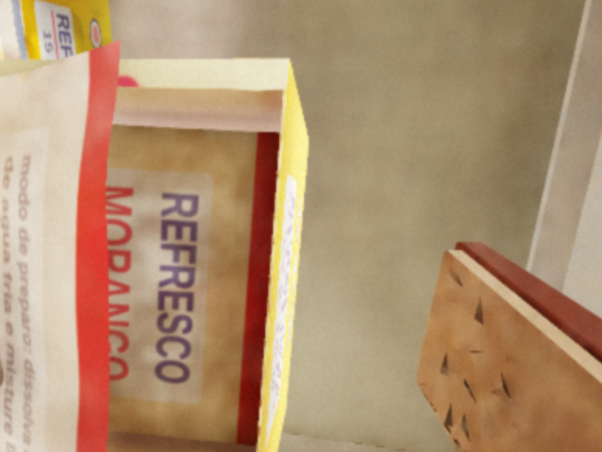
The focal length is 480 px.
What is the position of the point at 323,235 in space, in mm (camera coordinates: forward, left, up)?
(379, -14, -10)

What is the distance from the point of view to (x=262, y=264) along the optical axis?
0.126 meters

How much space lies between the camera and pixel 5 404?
68mm

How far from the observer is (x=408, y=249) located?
378mm

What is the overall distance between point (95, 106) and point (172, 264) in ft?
0.233

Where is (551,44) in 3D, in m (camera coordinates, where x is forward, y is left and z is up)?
(0.355, -0.153, 0.110)

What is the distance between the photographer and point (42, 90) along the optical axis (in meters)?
0.066

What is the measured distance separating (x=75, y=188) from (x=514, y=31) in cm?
35.5

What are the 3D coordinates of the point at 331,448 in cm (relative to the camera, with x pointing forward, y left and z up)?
(40.3, -2.4, -19.5)

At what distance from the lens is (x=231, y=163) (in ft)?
0.411

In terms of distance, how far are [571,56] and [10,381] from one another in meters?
0.379

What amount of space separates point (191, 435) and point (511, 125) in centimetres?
31.5

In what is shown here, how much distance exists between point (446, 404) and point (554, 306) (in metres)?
0.021

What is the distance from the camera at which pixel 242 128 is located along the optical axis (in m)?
0.143

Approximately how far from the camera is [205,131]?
0.412 ft

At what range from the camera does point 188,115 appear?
127 mm

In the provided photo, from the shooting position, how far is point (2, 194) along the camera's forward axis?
0.224 ft
